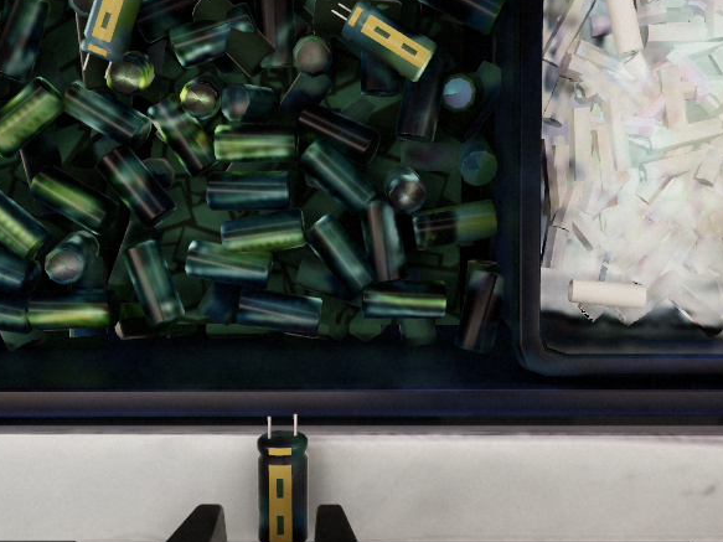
Work out whether pixel column 518, row 367 or the tall green capacitor seen at column 279, row 528 is the more distant one.
A: the tall green capacitor seen at column 279, row 528 B: pixel column 518, row 367
B
Could you figure out which of pixel column 295, row 460 and pixel column 186, row 185 is farther away?
A: pixel column 186, row 185 B: pixel column 295, row 460
A
Estimate the distance from the camera to pixel column 505, row 72.
A: 321 mm B: 1136 mm C: 604 mm D: 171 mm
D
How far back from the lens is pixel column 169, row 434?
A: 67 mm B: 15 mm C: 32 mm D: 139 mm
D
Estimate depth: pixel column 470, row 235.
A: 355 mm B: 250 mm C: 125 mm D: 177 mm
D
